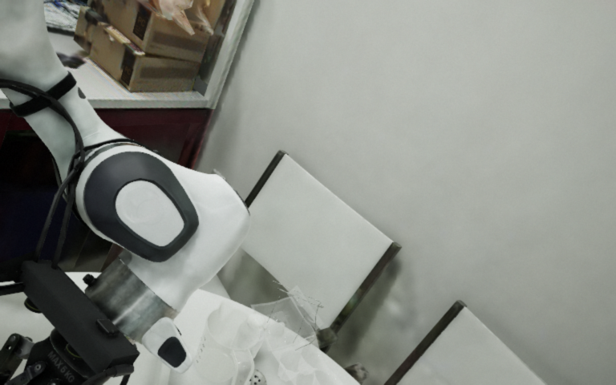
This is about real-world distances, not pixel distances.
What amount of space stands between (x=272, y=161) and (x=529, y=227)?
702 millimetres

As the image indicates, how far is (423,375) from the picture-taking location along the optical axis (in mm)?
1216

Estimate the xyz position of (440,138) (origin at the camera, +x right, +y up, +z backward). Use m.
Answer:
(0.323, 0.132, -1.278)

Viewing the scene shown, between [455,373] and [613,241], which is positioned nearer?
[613,241]

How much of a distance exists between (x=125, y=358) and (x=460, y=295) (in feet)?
3.332

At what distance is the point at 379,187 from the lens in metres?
1.402

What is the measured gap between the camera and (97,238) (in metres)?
2.029

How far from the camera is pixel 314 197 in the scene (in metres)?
1.433

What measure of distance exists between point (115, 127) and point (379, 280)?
4.305 feet

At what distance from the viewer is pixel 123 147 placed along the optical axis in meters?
0.495

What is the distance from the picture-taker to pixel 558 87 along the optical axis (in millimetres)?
1102

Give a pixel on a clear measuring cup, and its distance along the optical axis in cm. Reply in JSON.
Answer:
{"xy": [235, 357], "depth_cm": 72.4}

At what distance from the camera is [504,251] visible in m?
1.214

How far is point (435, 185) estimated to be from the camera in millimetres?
1302

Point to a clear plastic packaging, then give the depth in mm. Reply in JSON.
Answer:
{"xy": [283, 339], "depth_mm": 892}

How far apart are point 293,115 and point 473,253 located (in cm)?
64.8

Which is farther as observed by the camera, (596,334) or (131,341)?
(596,334)

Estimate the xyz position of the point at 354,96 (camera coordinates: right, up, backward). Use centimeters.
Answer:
(12.6, 25.8, -141.6)

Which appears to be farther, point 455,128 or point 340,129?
point 340,129
